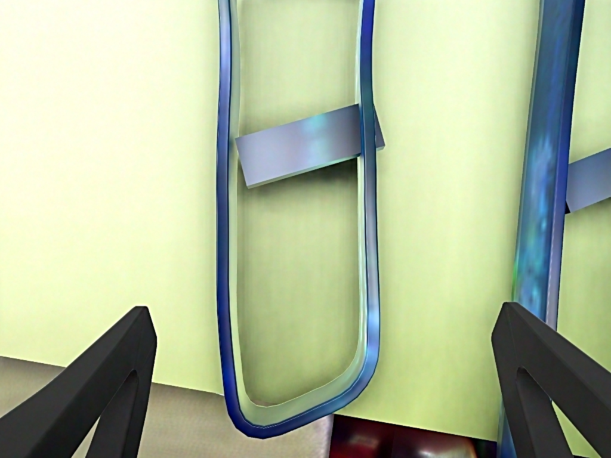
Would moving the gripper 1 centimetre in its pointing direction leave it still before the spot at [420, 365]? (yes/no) Yes.
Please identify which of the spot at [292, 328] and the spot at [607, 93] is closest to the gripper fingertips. The closer one is the spot at [292, 328].
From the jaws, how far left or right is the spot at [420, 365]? From here, 3.9 centimetres right.
